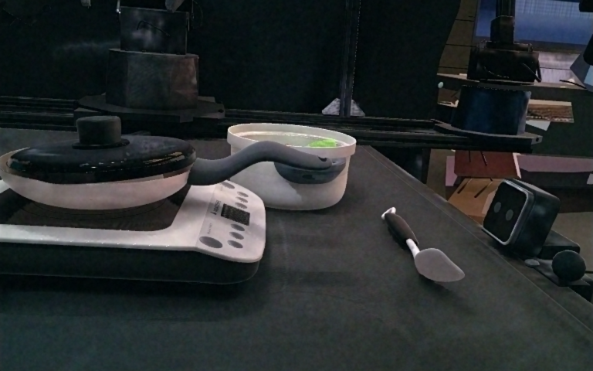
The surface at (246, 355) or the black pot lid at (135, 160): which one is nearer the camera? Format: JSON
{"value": "surface at (246, 355)"}
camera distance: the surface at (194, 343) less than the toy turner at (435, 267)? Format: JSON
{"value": true}
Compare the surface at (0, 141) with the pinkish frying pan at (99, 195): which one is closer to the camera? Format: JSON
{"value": "pinkish frying pan at (99, 195)"}
